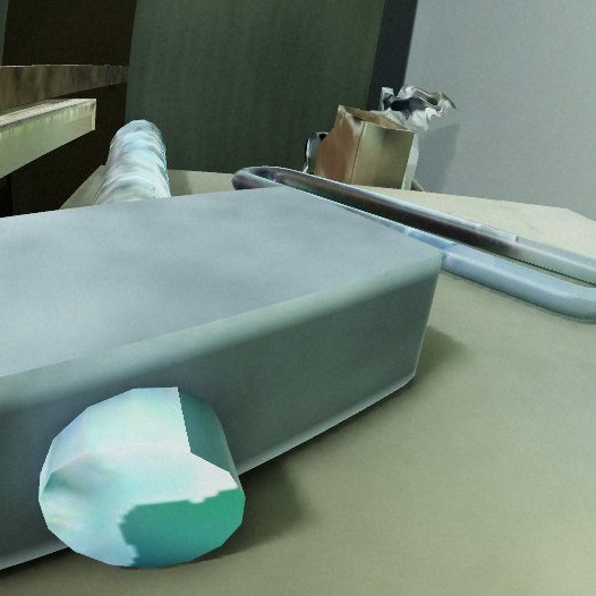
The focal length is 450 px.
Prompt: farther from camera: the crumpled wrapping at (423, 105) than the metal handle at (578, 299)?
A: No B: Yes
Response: B: Yes

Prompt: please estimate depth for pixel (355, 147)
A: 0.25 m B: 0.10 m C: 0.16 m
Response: A: 0.25 m

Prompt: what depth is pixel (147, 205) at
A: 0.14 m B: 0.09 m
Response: B: 0.09 m

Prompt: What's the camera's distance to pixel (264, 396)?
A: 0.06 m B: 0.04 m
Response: A: 0.06 m

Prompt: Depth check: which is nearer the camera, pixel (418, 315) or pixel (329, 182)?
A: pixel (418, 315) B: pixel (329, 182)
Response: A: pixel (418, 315)

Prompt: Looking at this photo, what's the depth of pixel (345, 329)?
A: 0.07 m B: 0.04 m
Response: A: 0.07 m

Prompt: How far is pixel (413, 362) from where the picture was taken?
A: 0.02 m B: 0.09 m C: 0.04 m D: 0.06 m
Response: B: 0.09 m

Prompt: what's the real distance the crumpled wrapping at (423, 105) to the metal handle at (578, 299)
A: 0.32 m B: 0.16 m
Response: A: 0.32 m

